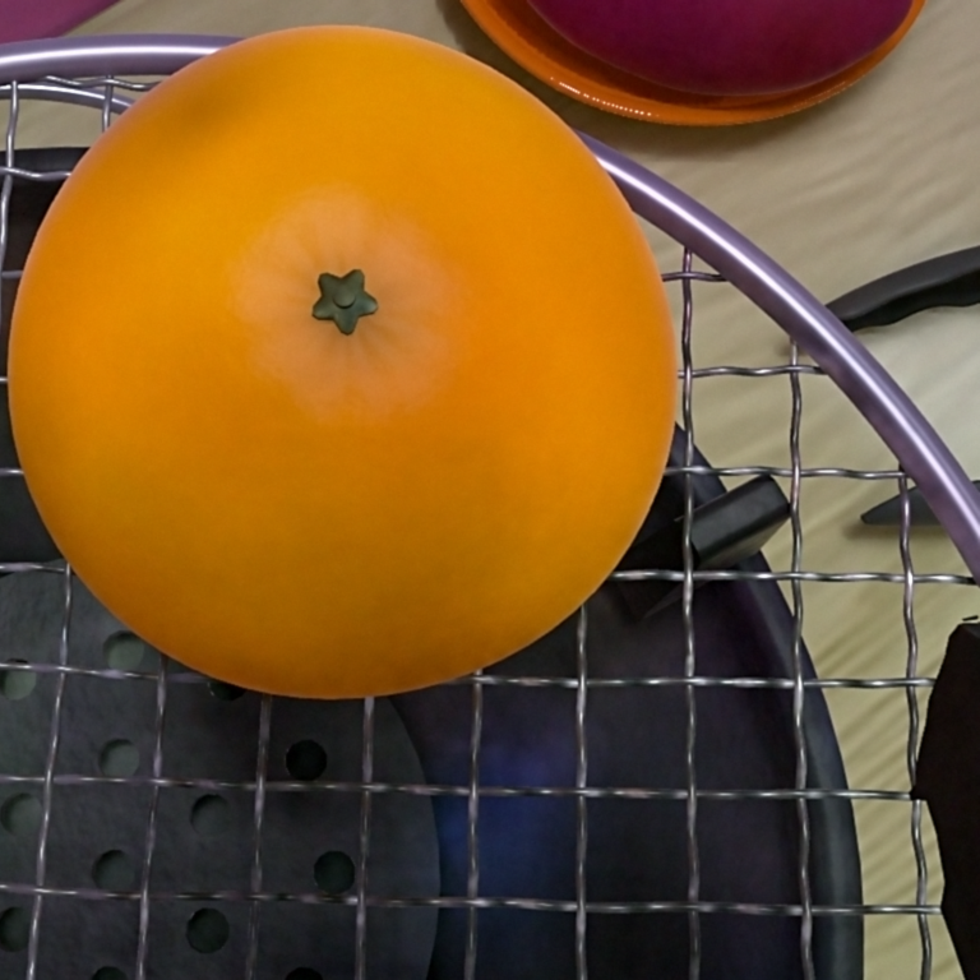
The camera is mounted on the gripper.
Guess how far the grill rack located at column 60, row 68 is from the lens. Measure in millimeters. 191
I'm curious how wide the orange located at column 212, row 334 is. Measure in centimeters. 6.9
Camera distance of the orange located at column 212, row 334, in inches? 4.8
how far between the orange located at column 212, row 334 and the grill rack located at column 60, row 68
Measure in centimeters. 8.8
